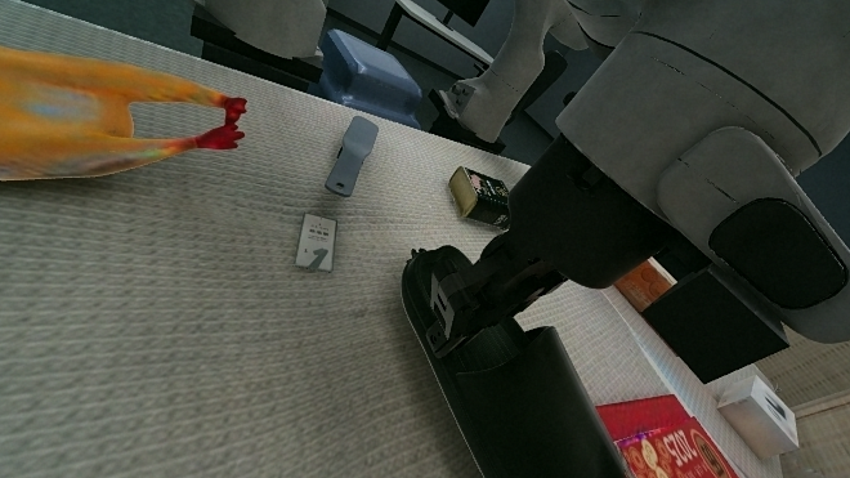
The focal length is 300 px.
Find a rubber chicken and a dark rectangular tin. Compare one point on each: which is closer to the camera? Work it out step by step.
Rubber chicken: at (3, 135), depth ≈ 16.3 cm
Dark rectangular tin: at (477, 195), depth ≈ 45.0 cm
Comparison: 16.3 < 45.0
Closer to the camera: rubber chicken
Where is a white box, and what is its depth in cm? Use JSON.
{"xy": [751, 394], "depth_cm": 47.0}
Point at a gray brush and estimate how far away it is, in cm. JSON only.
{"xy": [363, 146], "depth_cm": 39.8}
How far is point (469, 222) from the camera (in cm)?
47.7
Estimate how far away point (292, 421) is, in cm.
18.3
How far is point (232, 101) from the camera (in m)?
0.234
